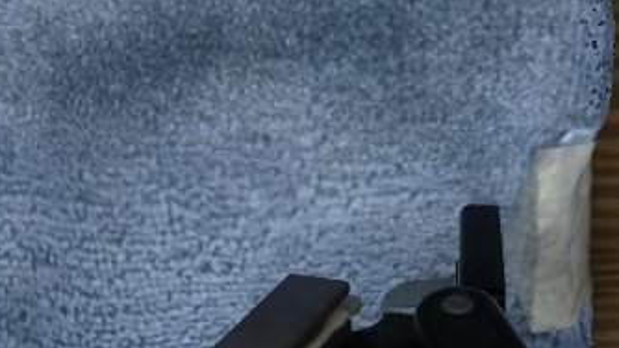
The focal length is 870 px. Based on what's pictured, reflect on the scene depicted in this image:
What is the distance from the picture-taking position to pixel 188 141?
6.84 inches

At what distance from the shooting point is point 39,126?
18.8 cm

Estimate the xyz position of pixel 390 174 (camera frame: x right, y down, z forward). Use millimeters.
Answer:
(16, 0, 172)

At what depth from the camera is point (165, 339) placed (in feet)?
0.641

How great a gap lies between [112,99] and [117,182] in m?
0.016

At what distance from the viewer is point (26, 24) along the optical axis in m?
0.182

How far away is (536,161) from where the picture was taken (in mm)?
172

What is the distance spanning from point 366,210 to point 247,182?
24 mm

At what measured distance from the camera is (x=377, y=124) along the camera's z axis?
166mm

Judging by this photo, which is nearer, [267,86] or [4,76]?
[267,86]

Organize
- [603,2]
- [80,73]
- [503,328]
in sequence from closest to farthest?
[503,328], [603,2], [80,73]

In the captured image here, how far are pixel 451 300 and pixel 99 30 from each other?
0.095 meters

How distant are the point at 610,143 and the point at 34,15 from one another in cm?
12.6

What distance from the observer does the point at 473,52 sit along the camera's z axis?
15.8cm

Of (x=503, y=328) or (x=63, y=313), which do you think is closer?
(x=503, y=328)

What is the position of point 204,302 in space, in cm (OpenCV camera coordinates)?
(-2.2, 2.8, 19.0)

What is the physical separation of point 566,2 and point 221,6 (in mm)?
64

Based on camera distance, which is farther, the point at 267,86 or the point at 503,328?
the point at 267,86

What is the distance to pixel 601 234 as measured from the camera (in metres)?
0.203

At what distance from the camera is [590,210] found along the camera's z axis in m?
0.193

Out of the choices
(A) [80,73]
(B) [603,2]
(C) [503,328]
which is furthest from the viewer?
(A) [80,73]

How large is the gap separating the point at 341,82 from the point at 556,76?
0.041 m

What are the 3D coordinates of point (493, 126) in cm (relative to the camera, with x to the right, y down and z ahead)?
(3.6, -0.9, 16.6)
